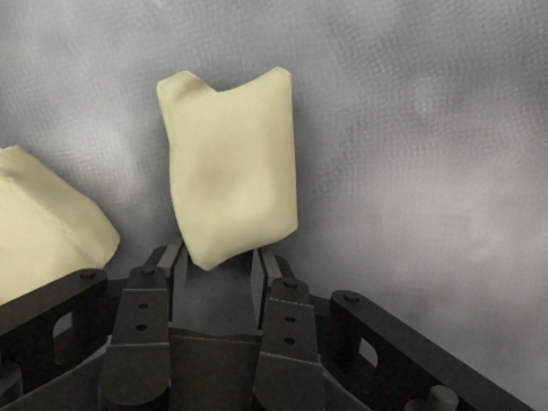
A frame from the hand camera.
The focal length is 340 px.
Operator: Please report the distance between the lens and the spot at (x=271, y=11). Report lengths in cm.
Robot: ~13.9cm
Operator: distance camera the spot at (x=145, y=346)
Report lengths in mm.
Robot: ~62mm
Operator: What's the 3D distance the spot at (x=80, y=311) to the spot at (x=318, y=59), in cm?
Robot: ~13.1cm
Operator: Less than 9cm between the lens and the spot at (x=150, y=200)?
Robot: no
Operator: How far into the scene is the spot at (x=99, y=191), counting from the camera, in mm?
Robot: ~146mm
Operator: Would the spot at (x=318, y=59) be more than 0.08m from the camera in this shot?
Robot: yes
